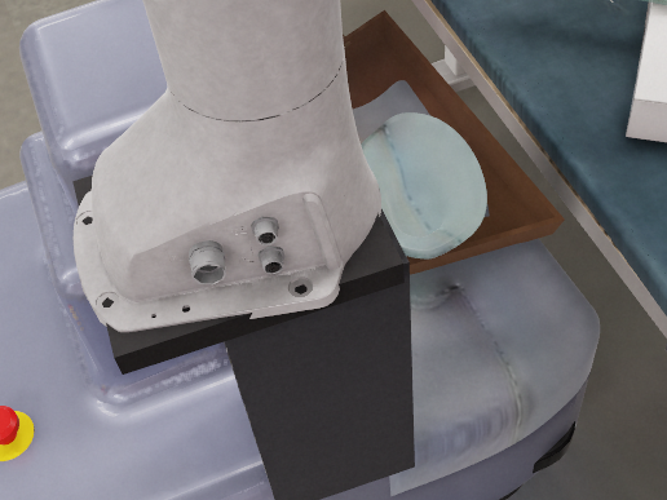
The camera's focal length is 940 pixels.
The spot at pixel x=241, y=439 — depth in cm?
about 95.6 cm
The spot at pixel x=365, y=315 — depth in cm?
about 69.9 cm
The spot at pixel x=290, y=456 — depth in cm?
about 82.6 cm
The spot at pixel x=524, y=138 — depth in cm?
about 77.1 cm
